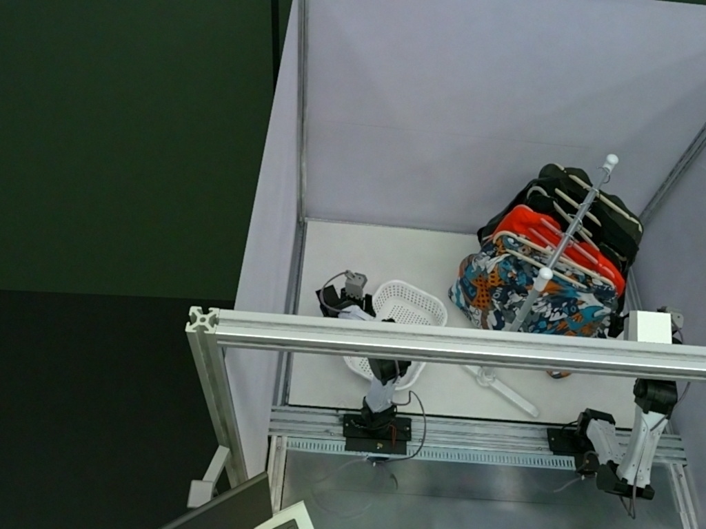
Question: Can you estimate how far the point at (28, 439) is from the white plastic basket located at (431, 317) (centimetres)?
Answer: 169

Question: Kindly provide the distance between the point at (606, 204) and the point at (26, 523). (Unit: centimetres)
Answer: 230

Question: From the camera's point of view, is the point at (58, 484) more than 590 centimeters away?
Answer: No

Question: Check: the white plastic basket located at (431, 317) nearer than 100 centimeters to camera?
Answer: No

